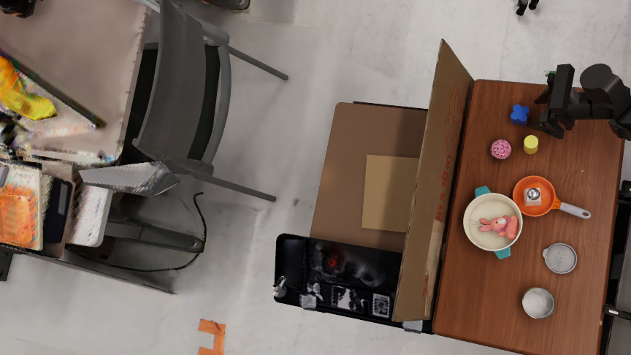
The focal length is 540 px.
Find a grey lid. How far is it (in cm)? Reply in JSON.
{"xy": [559, 252], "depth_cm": 116.5}
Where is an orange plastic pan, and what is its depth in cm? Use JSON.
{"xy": [545, 186], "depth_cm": 119.5}
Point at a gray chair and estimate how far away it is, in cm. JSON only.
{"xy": [172, 101], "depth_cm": 157.9}
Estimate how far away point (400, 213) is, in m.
1.40
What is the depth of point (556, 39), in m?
2.02
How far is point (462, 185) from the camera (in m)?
1.25
